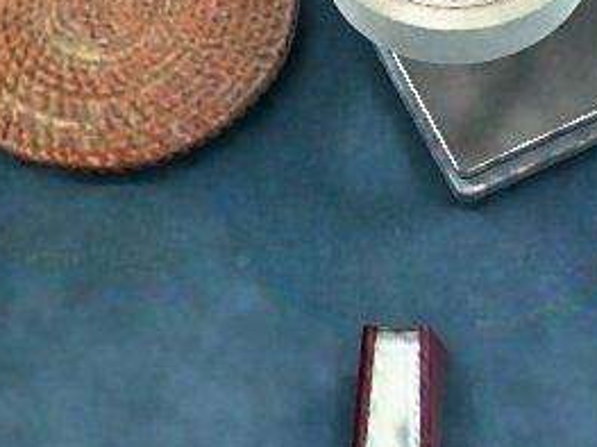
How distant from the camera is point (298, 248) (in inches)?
15.00

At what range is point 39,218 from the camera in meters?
0.405

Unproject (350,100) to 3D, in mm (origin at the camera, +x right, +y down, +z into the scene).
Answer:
(22, -50, 405)

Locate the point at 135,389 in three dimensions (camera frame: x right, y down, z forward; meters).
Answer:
(-0.062, 0.064, 0.367)

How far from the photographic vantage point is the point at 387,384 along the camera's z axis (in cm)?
32.3

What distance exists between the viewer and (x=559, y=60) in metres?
0.375

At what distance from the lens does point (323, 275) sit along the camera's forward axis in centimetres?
37.4

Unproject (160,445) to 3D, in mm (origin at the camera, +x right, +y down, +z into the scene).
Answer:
(-52, 84, 356)

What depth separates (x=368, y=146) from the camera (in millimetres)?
395

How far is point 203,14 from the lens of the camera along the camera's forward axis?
42.5 cm

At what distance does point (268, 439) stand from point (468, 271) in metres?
0.100

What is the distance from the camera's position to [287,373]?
0.360m

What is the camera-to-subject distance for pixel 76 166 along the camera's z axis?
40.4 cm

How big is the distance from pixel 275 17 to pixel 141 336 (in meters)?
0.146
